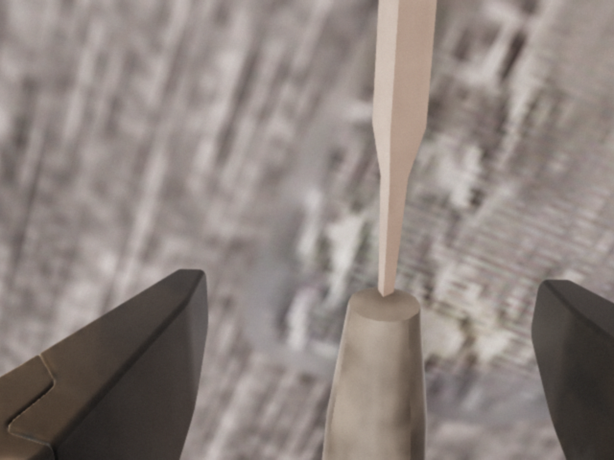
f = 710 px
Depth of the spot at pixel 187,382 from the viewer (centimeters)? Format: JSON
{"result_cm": 9.7}

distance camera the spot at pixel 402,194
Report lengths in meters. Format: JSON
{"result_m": 0.111}

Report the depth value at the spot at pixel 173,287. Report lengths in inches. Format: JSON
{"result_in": 3.9}

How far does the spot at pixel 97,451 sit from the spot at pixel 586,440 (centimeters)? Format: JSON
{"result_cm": 6.0}

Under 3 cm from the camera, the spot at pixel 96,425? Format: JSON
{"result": false}

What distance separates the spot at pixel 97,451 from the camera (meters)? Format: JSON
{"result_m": 0.068}

